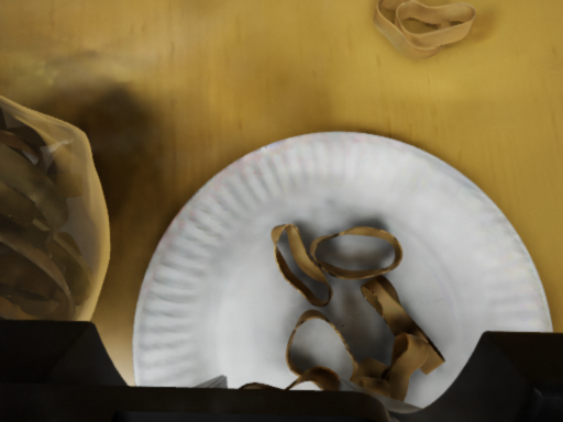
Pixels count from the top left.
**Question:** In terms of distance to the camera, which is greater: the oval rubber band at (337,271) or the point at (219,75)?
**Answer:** The point at (219,75).

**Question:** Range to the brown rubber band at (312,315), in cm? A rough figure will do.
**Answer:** 18 cm.

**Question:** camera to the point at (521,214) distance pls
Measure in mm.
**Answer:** 207 mm.

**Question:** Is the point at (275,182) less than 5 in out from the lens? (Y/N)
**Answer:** N.

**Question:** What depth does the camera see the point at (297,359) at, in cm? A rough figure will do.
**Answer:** 19 cm.

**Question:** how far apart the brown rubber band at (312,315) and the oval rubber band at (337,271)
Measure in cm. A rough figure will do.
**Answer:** 3 cm.

